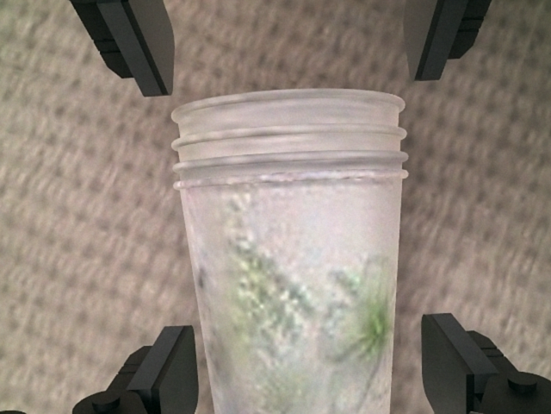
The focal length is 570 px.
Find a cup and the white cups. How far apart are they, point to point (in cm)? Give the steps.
Cup: pixel (349, 160), depth ≈ 14.6 cm
White cups: pixel (325, 231), depth ≈ 14.6 cm
Difference across the image ≈ 1.9 cm
Depth difference = 14.6 - 14.6 = 0.0 cm
Distance = √(difference across the image² + depth difference²) = √(1.9² + 0.0²) = 1.9 cm
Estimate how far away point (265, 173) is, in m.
0.143
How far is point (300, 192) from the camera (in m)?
0.144
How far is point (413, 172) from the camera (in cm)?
21.3
